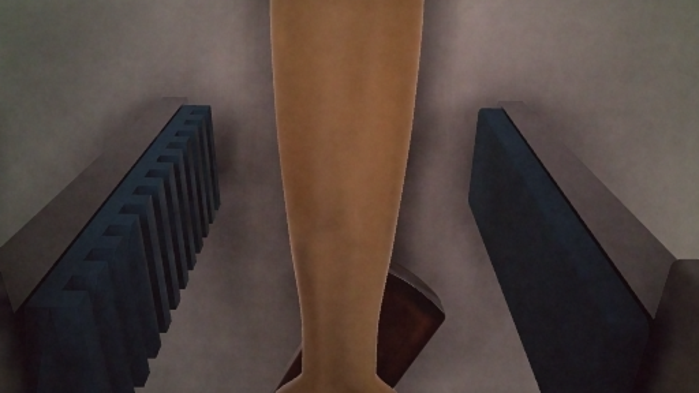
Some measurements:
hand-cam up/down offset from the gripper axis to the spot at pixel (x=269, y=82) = up by 0.009 meters
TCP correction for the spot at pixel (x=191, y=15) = left by 0.023 meters, then up by 0.018 meters
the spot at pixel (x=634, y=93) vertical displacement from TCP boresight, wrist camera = up by 0.007 meters
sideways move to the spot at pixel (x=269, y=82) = left by 0.011 meters
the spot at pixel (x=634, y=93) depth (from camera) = 0.092 meters
